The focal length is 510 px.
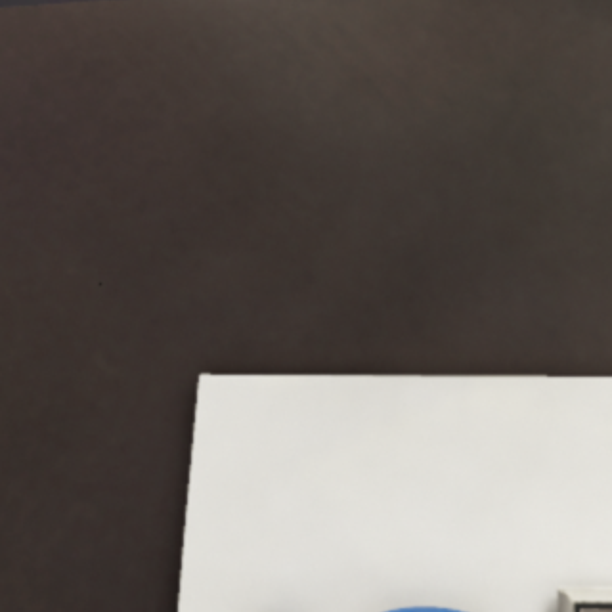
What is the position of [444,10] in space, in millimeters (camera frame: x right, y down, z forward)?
(56, -116, 198)

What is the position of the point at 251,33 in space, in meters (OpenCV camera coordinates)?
(-0.018, -0.105, 0.208)

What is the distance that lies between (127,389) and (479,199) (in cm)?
13.6

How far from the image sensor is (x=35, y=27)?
0.224m

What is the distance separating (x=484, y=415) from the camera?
5.89 inches

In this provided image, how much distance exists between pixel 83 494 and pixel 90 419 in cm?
2.3

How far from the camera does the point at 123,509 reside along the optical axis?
16.9 centimetres

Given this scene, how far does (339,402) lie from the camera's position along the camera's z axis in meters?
0.159

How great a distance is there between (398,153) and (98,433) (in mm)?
139

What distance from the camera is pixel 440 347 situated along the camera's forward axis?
164 mm

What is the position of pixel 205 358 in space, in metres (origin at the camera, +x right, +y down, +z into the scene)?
(-0.031, 0.018, 0.177)

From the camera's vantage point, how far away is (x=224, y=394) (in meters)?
0.166

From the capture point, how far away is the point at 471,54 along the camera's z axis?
191mm

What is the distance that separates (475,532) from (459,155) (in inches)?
5.06

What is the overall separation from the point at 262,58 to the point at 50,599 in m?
0.197

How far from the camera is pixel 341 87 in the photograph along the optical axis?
0.643ft

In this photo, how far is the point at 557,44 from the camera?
7.33 inches
